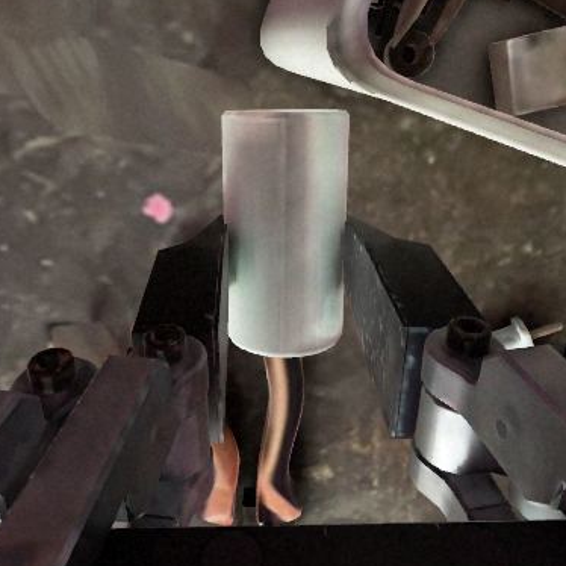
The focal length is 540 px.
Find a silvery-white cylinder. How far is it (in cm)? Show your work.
Location: (283, 279)
Opposite edges: (285, 108), (285, 356)
Size in the image = 356 - 108 = 248 px
Physical size: about 5.1 cm
Distance = focal length * physical size / size in the image = 540 * 5.1 / 248 = 11.1 cm
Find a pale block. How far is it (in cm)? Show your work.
Location: (525, 67)
Opposite edges: (525, 34), (542, 110)
Size in the image = sqrt((542 - 525)^2 + (110 - 34)^2) = 78 px
Physical size: about 3.0 cm
Distance = focal length * physical size / size in the image = 540 * 3.0 / 78 = 20.8 cm
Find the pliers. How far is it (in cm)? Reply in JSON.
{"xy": [277, 436], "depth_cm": 26.2}
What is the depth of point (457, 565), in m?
0.04
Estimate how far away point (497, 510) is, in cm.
6.5
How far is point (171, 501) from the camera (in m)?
0.07
